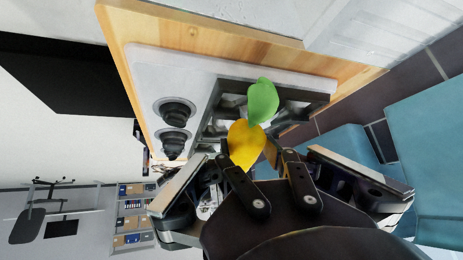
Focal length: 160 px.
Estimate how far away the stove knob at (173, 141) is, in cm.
26.0
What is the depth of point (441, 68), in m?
0.142
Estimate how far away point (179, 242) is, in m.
0.083
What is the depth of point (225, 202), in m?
0.087
